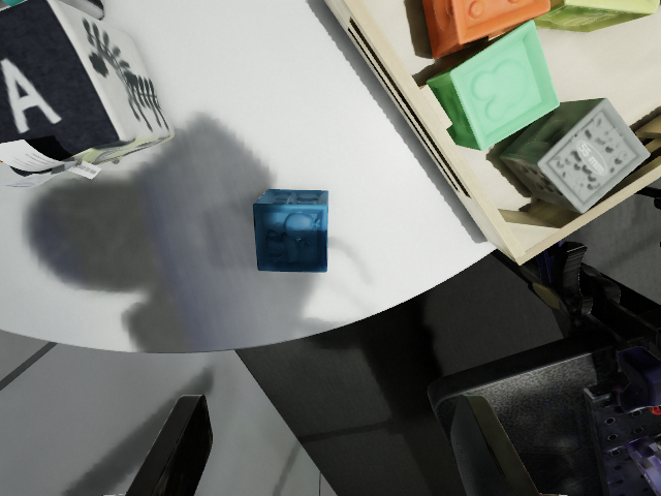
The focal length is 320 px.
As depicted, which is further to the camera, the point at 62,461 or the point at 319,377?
the point at 319,377

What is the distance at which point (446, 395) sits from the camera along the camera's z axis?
331mm

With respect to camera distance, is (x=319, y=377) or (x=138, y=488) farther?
(x=319, y=377)

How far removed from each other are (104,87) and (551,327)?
4.796 feet

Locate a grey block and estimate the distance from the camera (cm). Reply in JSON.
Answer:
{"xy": [563, 155], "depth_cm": 21.4}

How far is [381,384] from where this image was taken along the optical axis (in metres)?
1.311

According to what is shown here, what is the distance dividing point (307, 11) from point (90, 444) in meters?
0.817

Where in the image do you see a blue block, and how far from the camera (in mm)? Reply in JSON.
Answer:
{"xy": [279, 222], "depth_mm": 237}

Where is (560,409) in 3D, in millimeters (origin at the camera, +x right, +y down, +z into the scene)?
(240, 169, 335)

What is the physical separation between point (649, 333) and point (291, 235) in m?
0.330

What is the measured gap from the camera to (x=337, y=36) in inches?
9.33

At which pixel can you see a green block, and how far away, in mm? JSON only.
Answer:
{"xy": [484, 115], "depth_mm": 207}

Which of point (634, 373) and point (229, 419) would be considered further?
point (229, 419)

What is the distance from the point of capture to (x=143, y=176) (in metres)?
0.274

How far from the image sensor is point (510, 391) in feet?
1.070

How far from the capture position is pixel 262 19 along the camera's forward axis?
233 millimetres

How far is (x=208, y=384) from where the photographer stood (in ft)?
3.315

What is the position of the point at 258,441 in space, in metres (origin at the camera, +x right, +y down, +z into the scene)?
(-0.255, 0.688, 1.140)

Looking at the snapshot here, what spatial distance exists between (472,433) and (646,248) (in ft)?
4.753

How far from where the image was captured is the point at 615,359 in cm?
31.0
